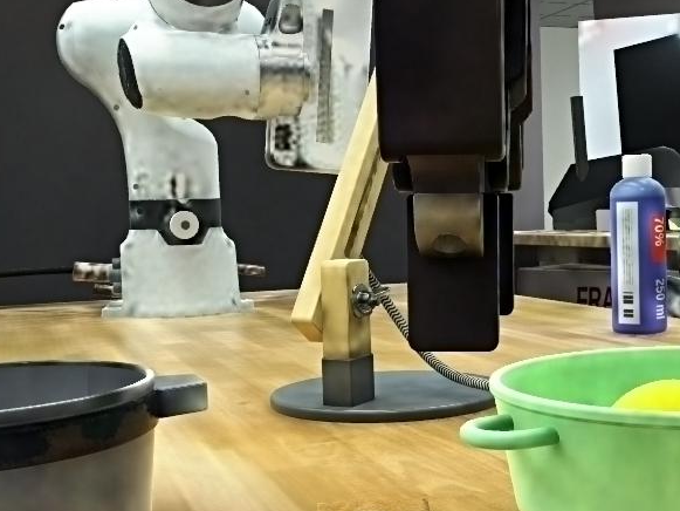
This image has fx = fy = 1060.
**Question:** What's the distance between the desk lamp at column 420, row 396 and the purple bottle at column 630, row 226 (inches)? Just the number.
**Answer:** 15.3

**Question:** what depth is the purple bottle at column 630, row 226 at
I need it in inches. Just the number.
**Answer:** 36.8

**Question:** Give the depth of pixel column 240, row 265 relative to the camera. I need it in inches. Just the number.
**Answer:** 55.7

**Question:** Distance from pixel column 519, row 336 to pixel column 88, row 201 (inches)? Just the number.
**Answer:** 55.7

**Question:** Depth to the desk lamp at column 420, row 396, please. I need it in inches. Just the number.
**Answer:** 24.8

